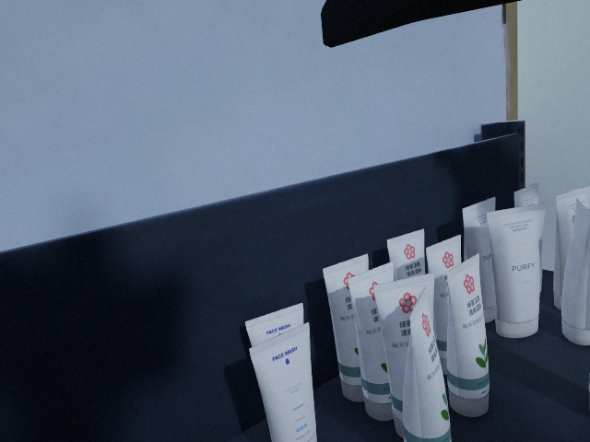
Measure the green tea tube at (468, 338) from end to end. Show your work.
Physical size ~ 15.4 cm
Edge pixels: (468, 258), (468, 417)
Size in the image = 417 - 258 = 159 px
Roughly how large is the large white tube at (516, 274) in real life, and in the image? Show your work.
Physical size ~ 16.5 cm
Edge pixels: (516, 207), (516, 337)
Size in the image = 337 - 207 = 130 px
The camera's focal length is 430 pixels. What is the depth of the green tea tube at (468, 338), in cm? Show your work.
Depth = focal length * physical size / size in the image = 430 * 15.4 / 159 = 41.6 cm
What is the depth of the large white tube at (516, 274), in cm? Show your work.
Depth = focal length * physical size / size in the image = 430 * 16.5 / 130 = 54.6 cm
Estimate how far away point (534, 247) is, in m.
0.53
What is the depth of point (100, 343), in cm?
34.3
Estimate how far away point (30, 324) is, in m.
0.31
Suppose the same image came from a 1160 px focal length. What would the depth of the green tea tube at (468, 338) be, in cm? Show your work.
Depth = focal length * physical size / size in the image = 1160 * 15.4 / 159 = 112.4 cm
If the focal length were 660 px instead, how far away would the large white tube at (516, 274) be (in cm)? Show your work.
Depth = focal length * physical size / size in the image = 660 * 16.5 / 130 = 83.8 cm
